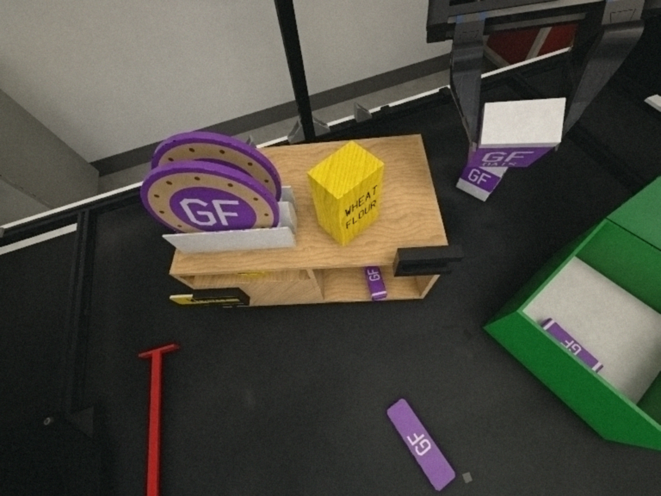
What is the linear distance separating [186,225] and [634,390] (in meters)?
0.490

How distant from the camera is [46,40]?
1.079m

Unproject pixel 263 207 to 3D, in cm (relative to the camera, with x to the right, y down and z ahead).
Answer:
(-5.7, -3.4, 23.1)

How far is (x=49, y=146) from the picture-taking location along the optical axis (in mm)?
1284

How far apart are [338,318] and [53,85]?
1693 mm

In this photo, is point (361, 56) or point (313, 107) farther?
point (313, 107)

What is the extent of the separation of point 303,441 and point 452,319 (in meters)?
0.232

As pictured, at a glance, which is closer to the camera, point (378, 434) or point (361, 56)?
point (378, 434)

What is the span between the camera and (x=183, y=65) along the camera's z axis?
4.249 ft

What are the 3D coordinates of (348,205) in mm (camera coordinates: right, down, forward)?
(14, -35, 222)

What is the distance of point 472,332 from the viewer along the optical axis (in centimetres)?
34.4

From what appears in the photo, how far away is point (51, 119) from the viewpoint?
1300 mm

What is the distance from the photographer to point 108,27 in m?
1.106

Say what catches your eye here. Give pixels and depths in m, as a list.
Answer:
- red stick (155, 460): 0.300 m
- purple box (505, 141): 0.207 m
- gf card (411, 430): 0.300 m
- flour (343, 217): 0.231 m
- bar (375, 275): 0.370 m

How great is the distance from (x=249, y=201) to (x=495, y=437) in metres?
0.351

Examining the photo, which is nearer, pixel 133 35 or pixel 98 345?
pixel 98 345

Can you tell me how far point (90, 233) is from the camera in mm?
468

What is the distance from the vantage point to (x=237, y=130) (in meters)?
1.654
